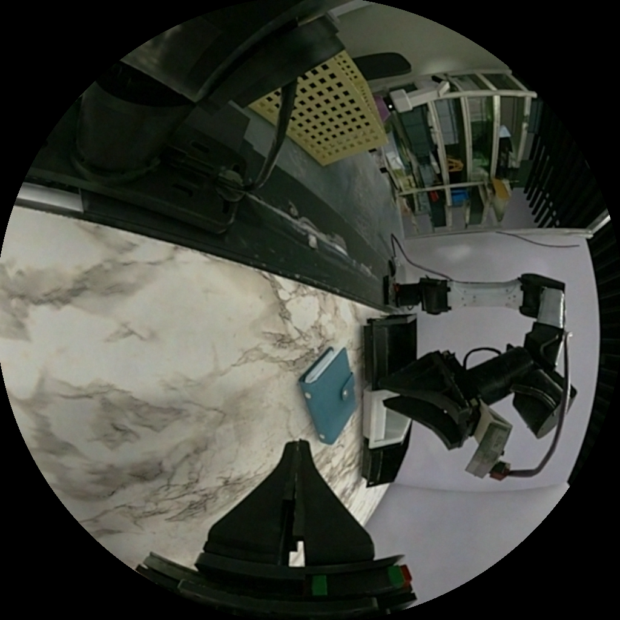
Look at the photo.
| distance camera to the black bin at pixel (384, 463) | 15.9 inches |
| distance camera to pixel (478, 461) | 4.4 inches |
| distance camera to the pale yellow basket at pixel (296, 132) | 8.4 inches |
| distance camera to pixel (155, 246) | 4.3 inches |
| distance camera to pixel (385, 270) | 20.4 inches |
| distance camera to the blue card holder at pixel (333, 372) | 9.4 inches |
